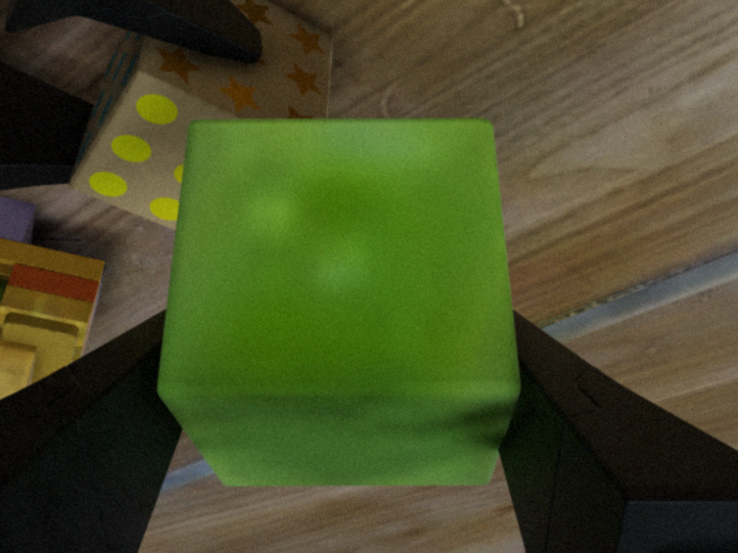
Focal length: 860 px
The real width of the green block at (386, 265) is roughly 5.3 cm.
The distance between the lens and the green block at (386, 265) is 13.8 cm.
